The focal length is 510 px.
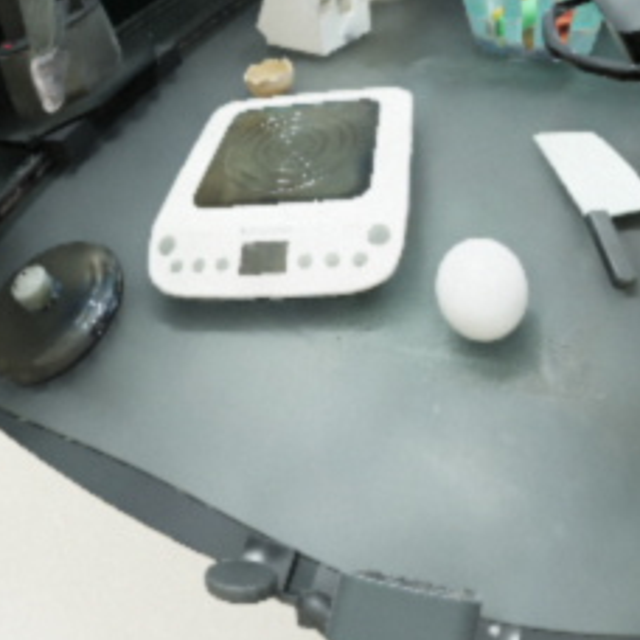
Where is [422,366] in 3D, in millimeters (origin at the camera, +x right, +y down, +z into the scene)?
(49, 23, 246)

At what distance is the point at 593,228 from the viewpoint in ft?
0.83

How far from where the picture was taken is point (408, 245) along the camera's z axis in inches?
11.62

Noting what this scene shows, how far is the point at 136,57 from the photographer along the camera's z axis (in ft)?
1.57

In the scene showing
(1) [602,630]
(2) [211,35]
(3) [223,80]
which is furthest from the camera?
(2) [211,35]

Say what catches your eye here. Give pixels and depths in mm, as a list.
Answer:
- toy white egg [489, 310]: 215 mm
- toy lid [18, 324]: 298 mm
- toy cooker [268, 203]: 291 mm
- toy cleaver [618, 186]: 273 mm

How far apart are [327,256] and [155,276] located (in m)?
0.10

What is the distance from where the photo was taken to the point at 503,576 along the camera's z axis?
0.590 feet

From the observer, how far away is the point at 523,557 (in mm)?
182

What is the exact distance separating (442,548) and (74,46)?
49.6 centimetres

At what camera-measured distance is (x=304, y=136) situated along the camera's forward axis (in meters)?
0.33

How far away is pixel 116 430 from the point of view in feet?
0.86

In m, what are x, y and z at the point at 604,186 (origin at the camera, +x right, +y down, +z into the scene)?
(0.176, -0.080, 0.276)

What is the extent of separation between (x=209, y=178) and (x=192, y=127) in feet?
0.48

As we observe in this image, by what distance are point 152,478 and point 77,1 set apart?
0.45 m

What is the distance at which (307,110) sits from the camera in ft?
1.14

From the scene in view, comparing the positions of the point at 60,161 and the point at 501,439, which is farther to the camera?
the point at 60,161

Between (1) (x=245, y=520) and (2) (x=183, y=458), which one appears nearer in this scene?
(1) (x=245, y=520)
